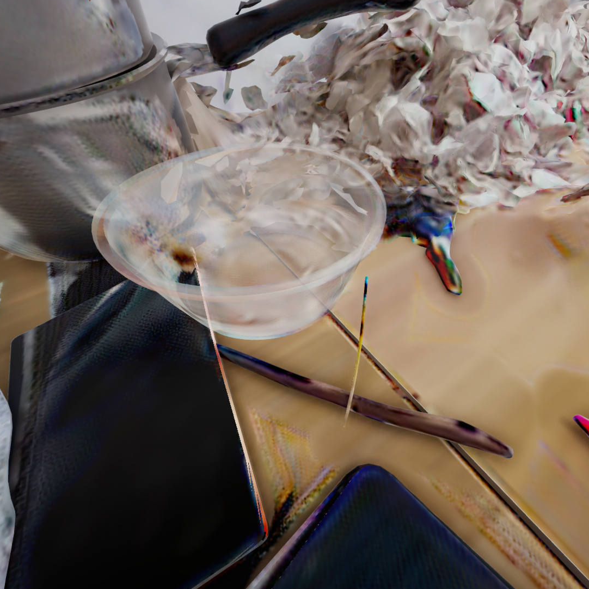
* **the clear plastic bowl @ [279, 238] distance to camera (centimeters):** 19.0
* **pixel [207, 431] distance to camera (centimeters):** 11.0
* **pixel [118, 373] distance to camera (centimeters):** 12.8
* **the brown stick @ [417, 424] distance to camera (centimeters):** 10.4
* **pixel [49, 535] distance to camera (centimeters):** 9.1
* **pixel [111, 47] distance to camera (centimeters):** 12.4
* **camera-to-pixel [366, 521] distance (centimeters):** 8.5
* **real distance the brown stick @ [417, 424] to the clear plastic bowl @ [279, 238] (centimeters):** 13.4
